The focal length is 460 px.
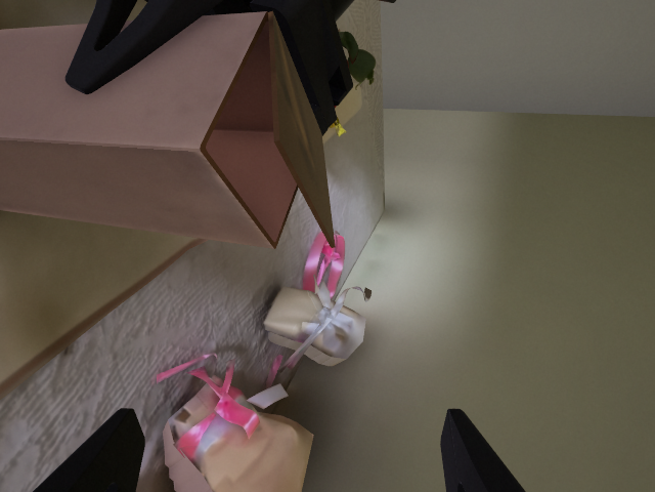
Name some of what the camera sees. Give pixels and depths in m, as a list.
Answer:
- cardboard box (194, 153): 0.138 m
- pink ribbon strand (160, 376): 0.435 m
- paper-wrapped gift (229, 456): 0.424 m
- wrapped box (287, 325): 0.601 m

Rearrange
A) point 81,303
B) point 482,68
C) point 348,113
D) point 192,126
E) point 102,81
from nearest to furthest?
point 192,126
point 102,81
point 81,303
point 348,113
point 482,68

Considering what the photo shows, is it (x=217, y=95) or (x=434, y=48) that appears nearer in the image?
(x=217, y=95)

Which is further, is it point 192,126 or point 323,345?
point 323,345

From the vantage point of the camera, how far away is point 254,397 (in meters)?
0.454

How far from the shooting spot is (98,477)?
0.298ft

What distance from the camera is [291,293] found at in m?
0.634

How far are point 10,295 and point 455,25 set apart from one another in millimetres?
1772

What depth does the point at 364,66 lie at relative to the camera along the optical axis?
57.1cm

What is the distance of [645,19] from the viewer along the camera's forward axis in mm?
1485

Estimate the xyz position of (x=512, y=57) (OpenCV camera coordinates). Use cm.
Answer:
(67.2, -68.3, 168.3)

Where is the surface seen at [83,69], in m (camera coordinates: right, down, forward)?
(-0.087, -0.063, 0.165)

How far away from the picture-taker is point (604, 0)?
1.499 metres

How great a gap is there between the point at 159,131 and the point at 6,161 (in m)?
0.086

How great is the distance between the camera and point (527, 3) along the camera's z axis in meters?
1.582

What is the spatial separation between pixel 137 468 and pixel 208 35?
0.137m

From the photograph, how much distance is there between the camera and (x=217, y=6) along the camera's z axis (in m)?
0.214

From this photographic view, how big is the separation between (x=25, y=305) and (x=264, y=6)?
24.7cm
